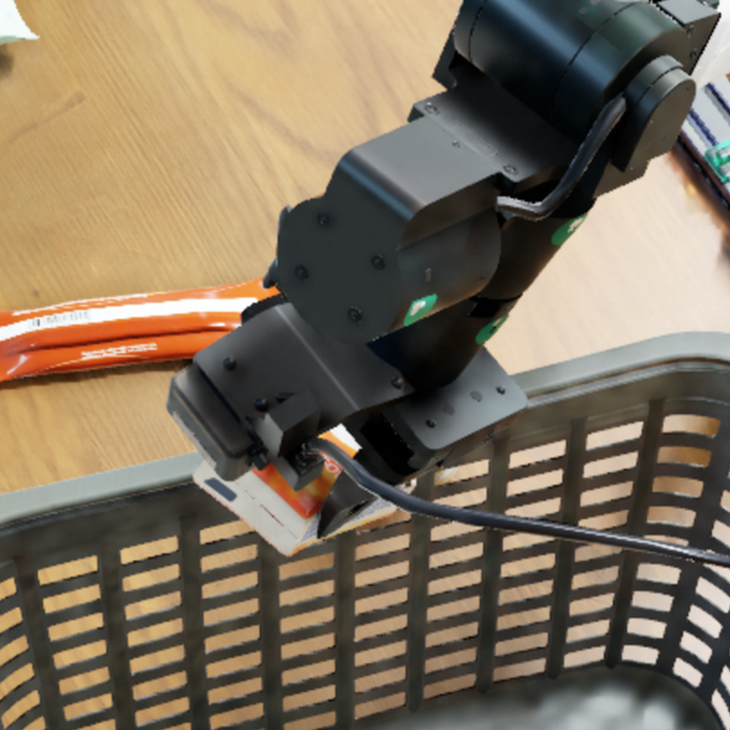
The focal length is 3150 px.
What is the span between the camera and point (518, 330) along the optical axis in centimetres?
174.0

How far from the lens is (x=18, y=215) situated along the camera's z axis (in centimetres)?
177.2

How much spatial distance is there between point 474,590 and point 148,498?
207 mm

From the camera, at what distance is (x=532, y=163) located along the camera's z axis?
44.74 inches

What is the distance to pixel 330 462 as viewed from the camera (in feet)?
4.270

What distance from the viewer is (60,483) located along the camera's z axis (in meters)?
1.353

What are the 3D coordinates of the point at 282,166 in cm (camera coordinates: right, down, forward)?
(-4.7, -11.3, 179.7)

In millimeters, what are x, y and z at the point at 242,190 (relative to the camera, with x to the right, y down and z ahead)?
(-69, -99, 1787)

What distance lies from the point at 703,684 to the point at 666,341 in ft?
0.769

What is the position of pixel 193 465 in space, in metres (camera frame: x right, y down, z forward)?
(-0.074, 0.043, 1.360)

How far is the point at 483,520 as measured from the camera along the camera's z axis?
44.39 inches

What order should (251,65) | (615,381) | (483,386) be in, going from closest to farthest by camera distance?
(483,386)
(615,381)
(251,65)

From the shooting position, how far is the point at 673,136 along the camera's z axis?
3.764 feet

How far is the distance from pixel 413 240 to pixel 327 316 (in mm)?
46

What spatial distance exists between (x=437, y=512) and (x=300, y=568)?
531mm

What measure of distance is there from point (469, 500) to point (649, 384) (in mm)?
289

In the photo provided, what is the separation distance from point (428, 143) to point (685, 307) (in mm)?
648

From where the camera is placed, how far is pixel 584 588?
1522 mm

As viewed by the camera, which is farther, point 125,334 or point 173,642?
point 125,334

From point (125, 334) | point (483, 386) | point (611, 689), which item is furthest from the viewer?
point (125, 334)

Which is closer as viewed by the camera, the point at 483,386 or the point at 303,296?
the point at 303,296

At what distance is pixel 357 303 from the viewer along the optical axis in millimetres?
1119

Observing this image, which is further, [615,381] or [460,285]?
[615,381]
